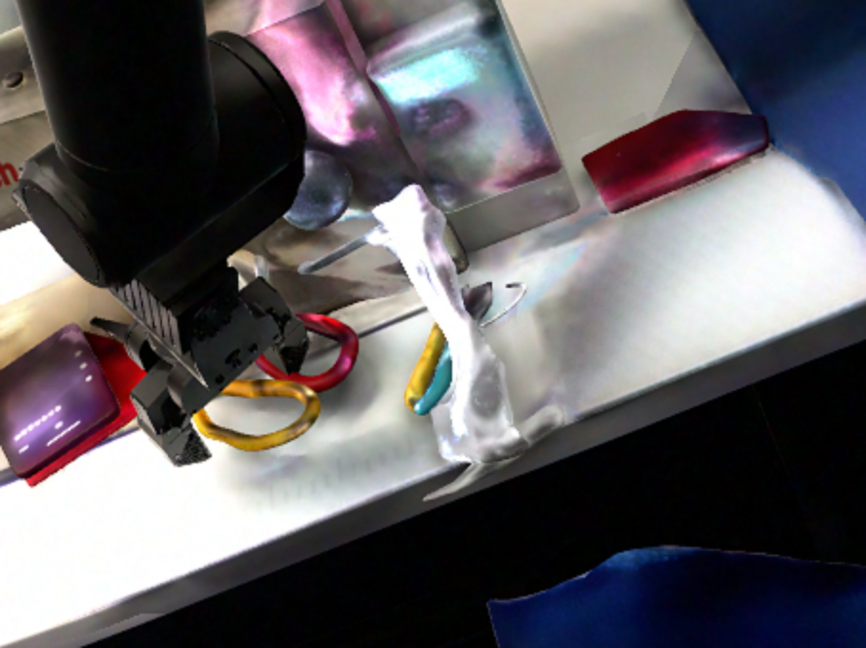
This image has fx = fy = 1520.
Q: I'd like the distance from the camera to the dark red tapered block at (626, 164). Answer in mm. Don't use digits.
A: one thousand seventy-two millimetres
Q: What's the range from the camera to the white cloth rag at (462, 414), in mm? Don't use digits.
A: nine hundred fifty-nine millimetres
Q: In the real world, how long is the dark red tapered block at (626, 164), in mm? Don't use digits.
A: one hundred twenty-two millimetres
